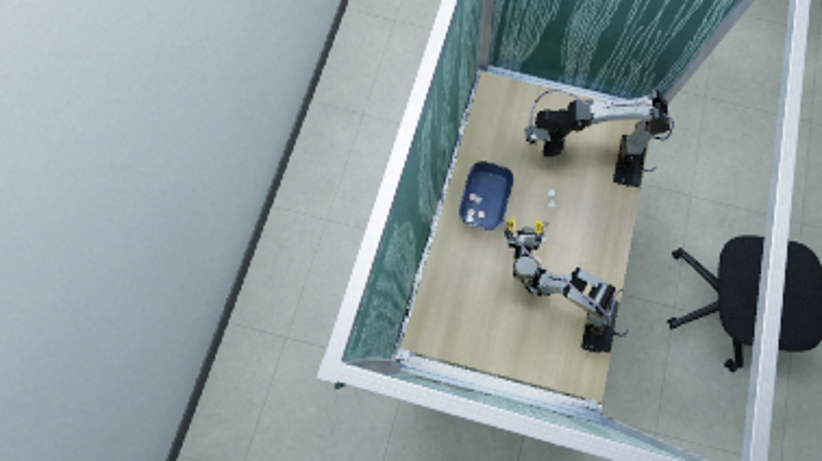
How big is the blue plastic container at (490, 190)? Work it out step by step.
Real size ≈ 24.4 cm
Edge pixels: (477, 227), (494, 163)
Apparent size = √((494 − 477)² + (227 − 163)²) = 66 px
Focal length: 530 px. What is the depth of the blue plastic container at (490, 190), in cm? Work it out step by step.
Distance = focal length × real size ÷ apparent size = 530 × 24.4 ÷ 66 = 195.9 cm
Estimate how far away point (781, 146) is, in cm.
104.3
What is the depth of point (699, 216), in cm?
275.8
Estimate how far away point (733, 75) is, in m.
2.99
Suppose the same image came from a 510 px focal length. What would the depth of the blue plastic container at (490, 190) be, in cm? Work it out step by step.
Distance = focal length × real size ÷ apparent size = 510 × 24.4 ÷ 66 = 188.5 cm
